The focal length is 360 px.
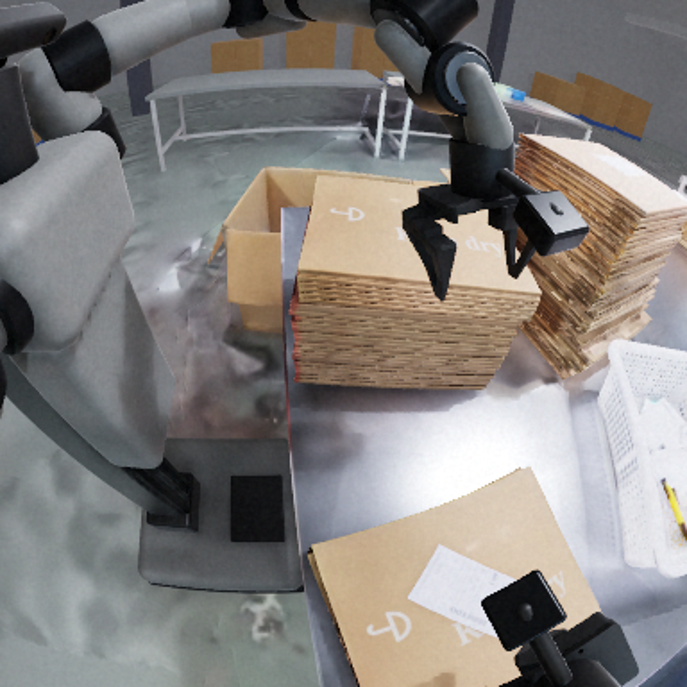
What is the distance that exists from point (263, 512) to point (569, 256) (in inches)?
36.91

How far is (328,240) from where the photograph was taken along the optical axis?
1.424 ft

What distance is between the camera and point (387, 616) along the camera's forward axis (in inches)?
12.67

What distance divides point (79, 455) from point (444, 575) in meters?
0.591

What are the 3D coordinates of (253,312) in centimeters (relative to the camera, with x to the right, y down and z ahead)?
(-39.0, -13.1, 152.2)

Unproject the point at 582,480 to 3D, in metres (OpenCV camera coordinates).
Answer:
(0.369, 0.226, 0.456)

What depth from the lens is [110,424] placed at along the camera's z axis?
0.343 meters

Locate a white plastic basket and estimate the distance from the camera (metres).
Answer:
(623, 428), 0.442 metres

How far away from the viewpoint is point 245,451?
40.80 inches

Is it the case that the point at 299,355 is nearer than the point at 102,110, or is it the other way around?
the point at 102,110

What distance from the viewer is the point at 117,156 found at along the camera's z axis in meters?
0.269

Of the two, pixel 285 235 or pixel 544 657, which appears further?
pixel 285 235

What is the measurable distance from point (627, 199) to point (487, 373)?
13.02 inches

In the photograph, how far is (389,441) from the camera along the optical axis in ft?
1.657

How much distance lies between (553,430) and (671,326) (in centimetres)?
59.6

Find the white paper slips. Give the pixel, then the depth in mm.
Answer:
(678, 469), 438 mm

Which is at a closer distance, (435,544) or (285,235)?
(435,544)

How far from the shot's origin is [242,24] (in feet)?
0.964

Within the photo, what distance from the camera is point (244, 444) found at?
41.39 inches
